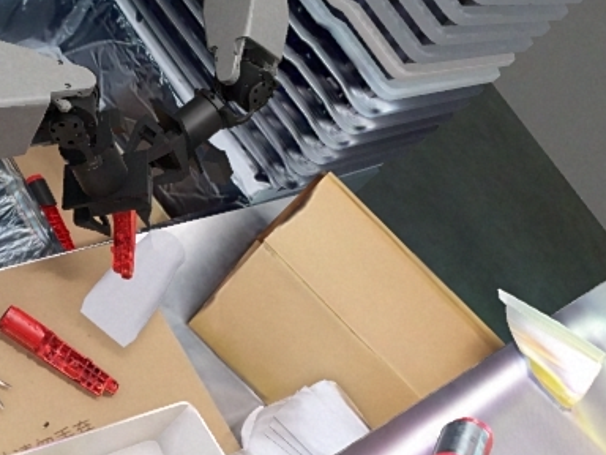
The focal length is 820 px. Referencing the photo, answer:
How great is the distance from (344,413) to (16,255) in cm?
51.4

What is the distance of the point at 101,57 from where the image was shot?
1.609 meters

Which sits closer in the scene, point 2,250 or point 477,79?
point 2,250

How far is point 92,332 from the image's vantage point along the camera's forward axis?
1.032 meters

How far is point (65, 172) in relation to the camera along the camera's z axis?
3.126ft

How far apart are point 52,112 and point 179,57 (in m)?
0.848

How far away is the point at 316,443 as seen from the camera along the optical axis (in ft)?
3.486

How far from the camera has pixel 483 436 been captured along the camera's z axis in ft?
2.149

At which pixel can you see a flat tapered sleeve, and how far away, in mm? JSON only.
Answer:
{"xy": [125, 321], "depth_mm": 1038}

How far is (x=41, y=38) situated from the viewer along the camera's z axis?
1.611 metres

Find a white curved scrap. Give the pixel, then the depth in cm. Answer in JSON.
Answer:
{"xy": [559, 372], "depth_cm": 84.4}

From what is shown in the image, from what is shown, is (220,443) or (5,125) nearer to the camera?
(5,125)

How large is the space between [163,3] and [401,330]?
843 millimetres

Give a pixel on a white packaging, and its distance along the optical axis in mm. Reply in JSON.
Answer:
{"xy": [322, 425], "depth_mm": 1087}

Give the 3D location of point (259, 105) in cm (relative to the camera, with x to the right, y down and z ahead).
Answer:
(-6.1, -16.6, 113.2)

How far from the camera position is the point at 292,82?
1.486 meters

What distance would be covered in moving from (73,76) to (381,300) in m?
0.584

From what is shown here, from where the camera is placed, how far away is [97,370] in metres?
0.989

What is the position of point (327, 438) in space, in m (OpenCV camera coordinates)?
(0.031, 0.279, 1.077)

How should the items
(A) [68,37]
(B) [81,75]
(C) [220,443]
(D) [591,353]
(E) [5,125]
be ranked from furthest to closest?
(A) [68,37] → (C) [220,443] → (D) [591,353] → (B) [81,75] → (E) [5,125]
